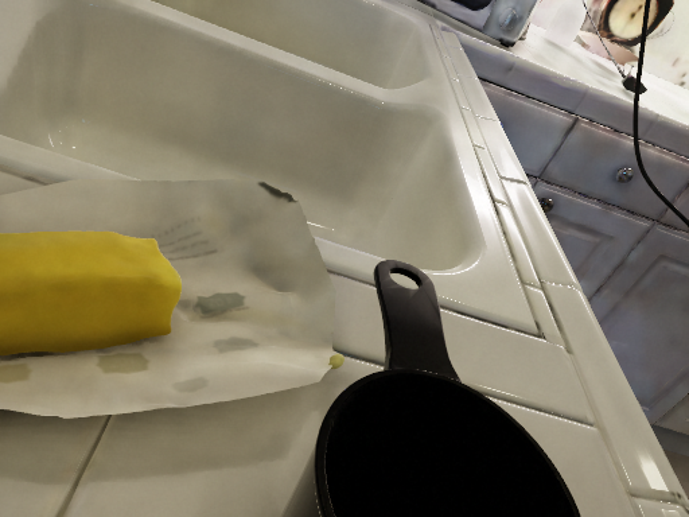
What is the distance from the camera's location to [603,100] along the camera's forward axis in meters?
1.022

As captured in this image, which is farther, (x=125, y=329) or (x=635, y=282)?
(x=635, y=282)

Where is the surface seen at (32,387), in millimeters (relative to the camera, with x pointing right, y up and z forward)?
(-101, -42, 172)

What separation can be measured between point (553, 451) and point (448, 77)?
58.3cm

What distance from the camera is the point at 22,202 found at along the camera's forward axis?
0.239m

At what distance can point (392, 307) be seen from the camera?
0.189 metres

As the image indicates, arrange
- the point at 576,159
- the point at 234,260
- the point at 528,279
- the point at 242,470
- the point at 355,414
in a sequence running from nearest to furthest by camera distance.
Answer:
the point at 355,414 < the point at 242,470 < the point at 234,260 < the point at 528,279 < the point at 576,159

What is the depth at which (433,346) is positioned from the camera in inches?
7.05

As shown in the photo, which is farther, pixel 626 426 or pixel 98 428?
pixel 626 426

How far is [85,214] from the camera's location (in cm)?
24.9

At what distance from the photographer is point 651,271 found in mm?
1283

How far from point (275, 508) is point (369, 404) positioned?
53 millimetres

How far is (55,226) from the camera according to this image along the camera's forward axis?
0.783ft

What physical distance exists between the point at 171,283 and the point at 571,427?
203 millimetres

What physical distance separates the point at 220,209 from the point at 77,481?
0.142 m

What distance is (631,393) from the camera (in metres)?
0.299

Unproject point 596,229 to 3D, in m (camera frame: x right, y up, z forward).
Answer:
(0.577, 0.066, 1.216)
